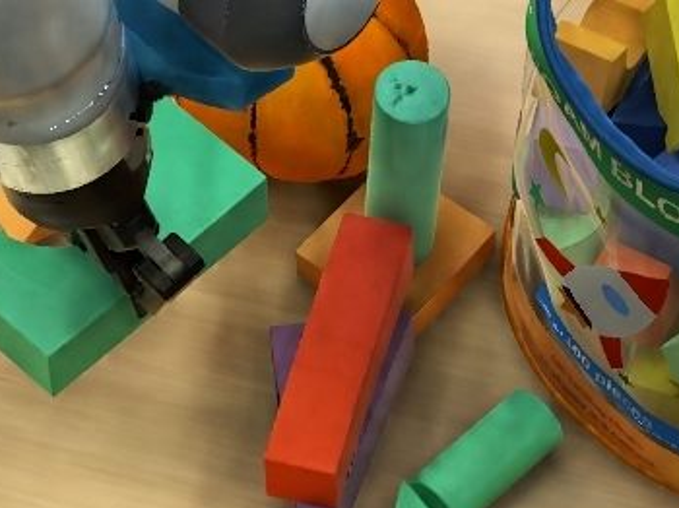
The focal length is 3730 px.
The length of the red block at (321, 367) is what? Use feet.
0.5 ft.
